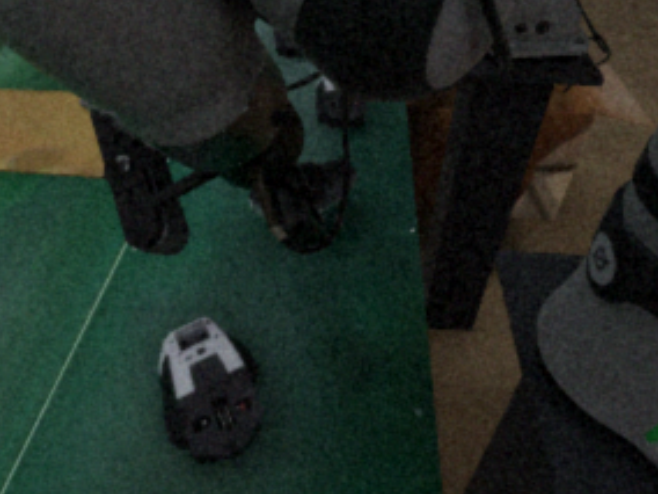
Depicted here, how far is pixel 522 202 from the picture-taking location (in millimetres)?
1599

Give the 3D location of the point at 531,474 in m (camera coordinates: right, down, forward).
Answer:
(0.214, 0.232, 0.556)

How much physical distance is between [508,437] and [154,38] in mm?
610

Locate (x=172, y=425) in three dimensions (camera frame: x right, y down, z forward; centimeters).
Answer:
(-10.9, 12.2, 37.9)

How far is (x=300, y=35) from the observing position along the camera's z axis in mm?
193

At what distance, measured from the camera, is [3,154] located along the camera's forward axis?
0.610 meters

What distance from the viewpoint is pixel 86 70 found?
0.191m

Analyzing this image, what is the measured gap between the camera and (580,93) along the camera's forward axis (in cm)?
144.0

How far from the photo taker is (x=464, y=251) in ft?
3.733

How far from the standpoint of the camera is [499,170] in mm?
965

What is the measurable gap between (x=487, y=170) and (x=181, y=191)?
76.6 cm

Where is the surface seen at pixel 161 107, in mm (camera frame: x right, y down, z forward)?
(-75, -64, 227)

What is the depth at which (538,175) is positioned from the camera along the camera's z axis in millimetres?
1514

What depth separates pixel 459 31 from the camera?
17.2cm
